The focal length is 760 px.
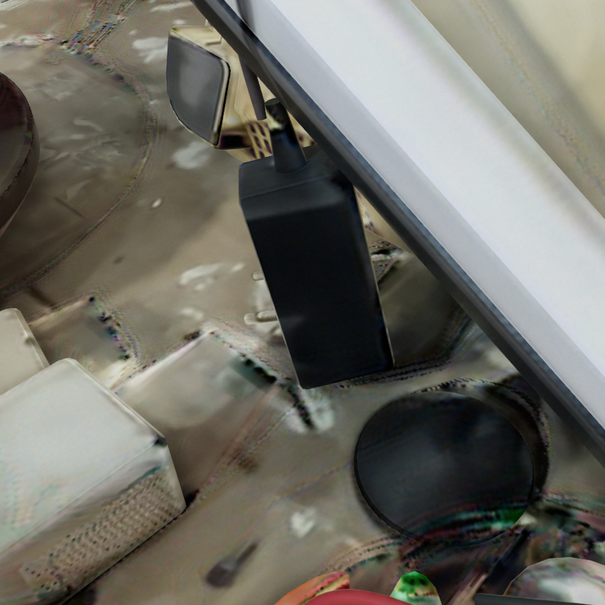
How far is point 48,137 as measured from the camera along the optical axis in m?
0.398

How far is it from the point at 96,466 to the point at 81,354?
0.295 feet

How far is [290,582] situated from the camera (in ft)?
0.739

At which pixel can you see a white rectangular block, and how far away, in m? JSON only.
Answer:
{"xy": [22, 501], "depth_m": 0.204}

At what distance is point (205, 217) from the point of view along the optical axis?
34.7cm

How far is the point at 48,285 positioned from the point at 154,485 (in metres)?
0.130

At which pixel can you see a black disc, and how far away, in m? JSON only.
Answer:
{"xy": [474, 482], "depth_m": 0.235}

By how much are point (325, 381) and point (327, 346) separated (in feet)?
0.049

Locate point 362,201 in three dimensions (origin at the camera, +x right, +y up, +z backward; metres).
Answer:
(0.023, 0.039, -0.294)

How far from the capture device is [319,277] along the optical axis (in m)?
0.233

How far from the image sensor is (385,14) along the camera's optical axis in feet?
0.599

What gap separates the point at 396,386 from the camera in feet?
0.901

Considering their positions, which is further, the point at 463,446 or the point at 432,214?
the point at 463,446

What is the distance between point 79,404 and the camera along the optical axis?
22.5 cm

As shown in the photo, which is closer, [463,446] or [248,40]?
[248,40]

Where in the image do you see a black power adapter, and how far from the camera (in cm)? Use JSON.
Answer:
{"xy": [326, 284], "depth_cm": 23.4}

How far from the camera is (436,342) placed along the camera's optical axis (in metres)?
0.288

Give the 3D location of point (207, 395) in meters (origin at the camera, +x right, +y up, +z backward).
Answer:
(-0.034, -0.034, -0.276)

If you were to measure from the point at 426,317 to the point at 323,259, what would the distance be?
83mm

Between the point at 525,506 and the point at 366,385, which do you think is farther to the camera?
the point at 366,385
